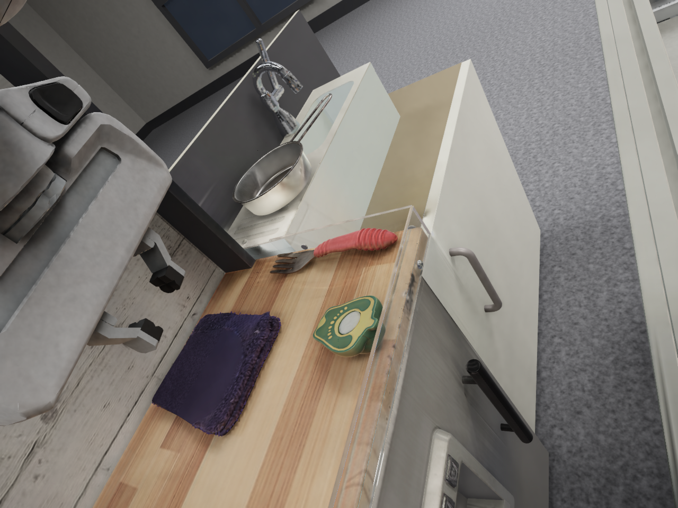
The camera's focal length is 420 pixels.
Question: Could you estimate how far the silver metal vessel located at column 272, row 180 is from the camera?
Answer: It's about 51.6 centimeters away.

Question: Of the fork located at column 360, row 240 and the green toy located at column 339, row 337, which has the smaller depth?
Answer: It looks like the green toy is nearer.

Question: Point column 52, row 182 vs the purple folded cloth located at column 239, row 345: is the first one nearer the camera? True or false?
Answer: True

Question: Estimate the camera's range to point column 60, row 320.
Answer: Around 22.8 centimeters.

Question: Need the farther of point column 30, row 228 and point column 79, row 187 from the camera.
Answer: Point column 79, row 187.

Question: Looking at this photo, would you say point column 134, row 343 is nearer to the camera than point column 367, row 229? True or false?
Answer: True

